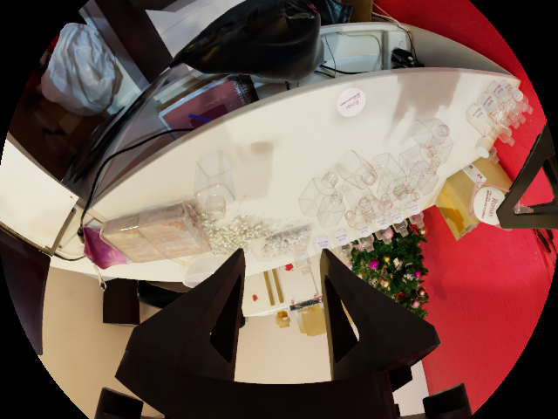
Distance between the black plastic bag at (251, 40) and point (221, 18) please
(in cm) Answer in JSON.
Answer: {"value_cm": 8}
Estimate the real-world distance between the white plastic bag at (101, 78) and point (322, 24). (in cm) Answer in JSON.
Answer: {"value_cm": 62}
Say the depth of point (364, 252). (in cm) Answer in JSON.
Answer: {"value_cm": 72}
